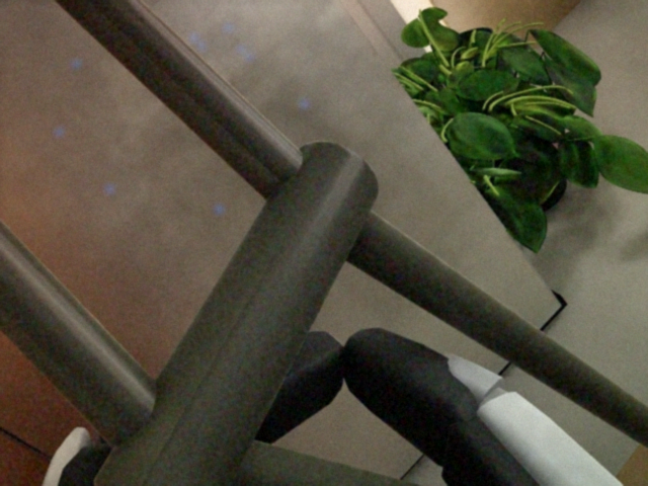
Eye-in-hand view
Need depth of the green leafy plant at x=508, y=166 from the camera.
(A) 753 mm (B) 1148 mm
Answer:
(B)
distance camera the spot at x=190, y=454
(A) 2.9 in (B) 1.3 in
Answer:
(A)
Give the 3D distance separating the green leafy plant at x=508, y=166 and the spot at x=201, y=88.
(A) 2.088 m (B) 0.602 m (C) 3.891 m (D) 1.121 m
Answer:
(D)
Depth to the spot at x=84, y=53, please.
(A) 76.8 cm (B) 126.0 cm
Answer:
(A)
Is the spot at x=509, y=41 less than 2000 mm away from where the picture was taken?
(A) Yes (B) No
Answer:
(A)
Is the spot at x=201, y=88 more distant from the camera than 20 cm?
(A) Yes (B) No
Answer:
(B)
